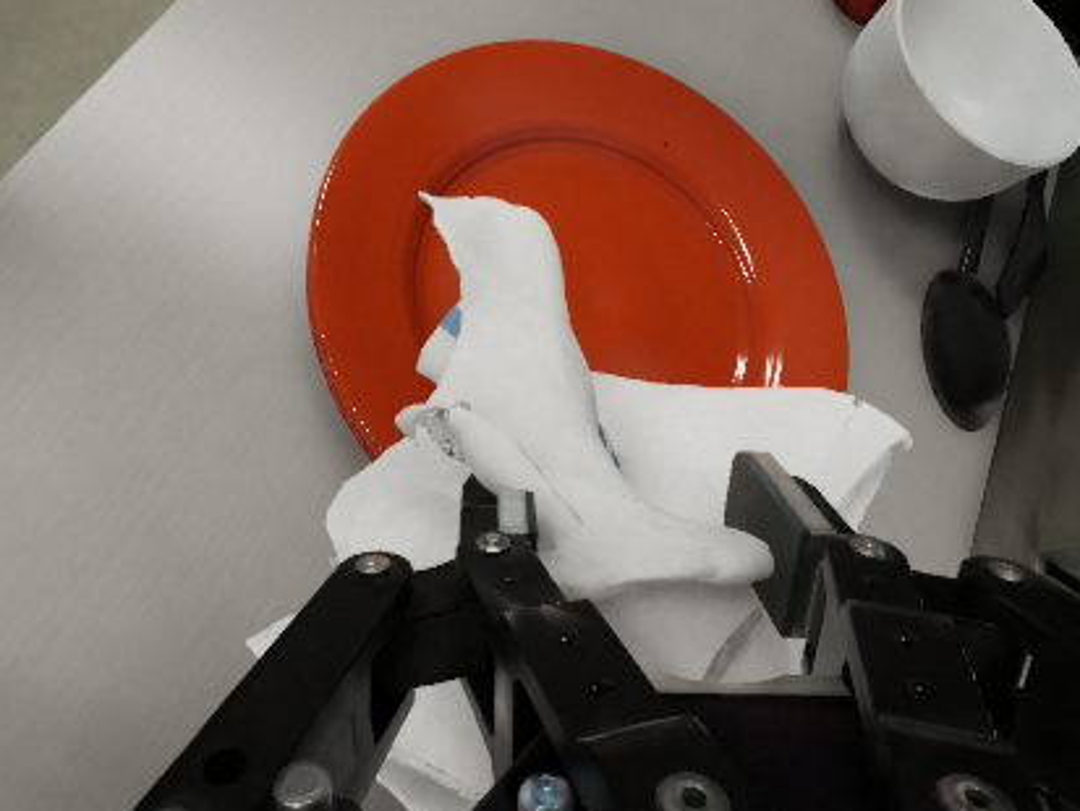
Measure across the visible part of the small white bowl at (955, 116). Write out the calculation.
Actual size ≈ 13.1 cm
Opposite edges: (847, 135), (1056, 30)
Size in the image = √((1056 − 847)² + (135 − 30)²) = 234 px
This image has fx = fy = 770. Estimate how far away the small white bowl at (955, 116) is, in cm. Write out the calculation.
Depth = focal length × actual size ÷ size in the image = 770 × 13.1 ÷ 234 = 43.1 cm
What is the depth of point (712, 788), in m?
0.069
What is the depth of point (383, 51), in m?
0.383
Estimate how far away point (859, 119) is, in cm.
42.4
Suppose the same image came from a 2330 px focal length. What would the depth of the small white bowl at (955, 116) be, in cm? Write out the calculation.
Depth = focal length × actual size ÷ size in the image = 2330 × 13.1 ÷ 234 = 130.4 cm
